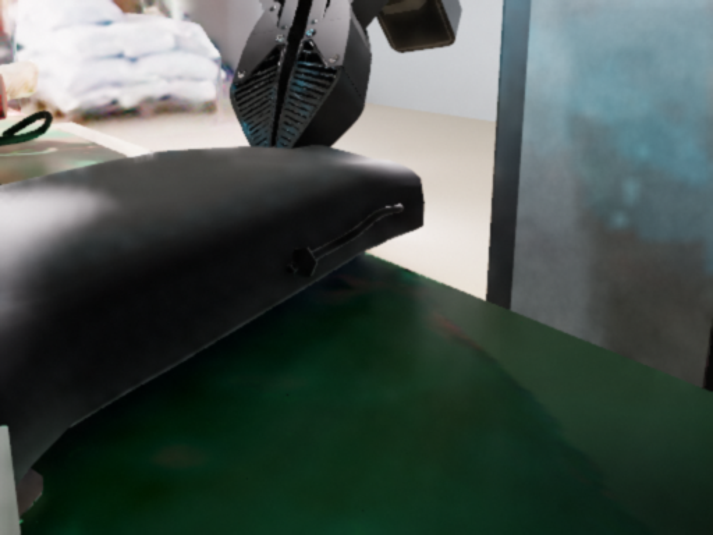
Give me the range from the camera to the point at column 201, row 204.
(A) 9.9 inches (B) 16.3 inches
=> A
Estimate how far from the lens the point at column 137, row 180 is.
(A) 17.1 inches (B) 11.2 inches
=> B
In this picture, how far from the camera is the point at column 132, row 265?
(A) 4.0 inches (B) 7.8 inches
=> B
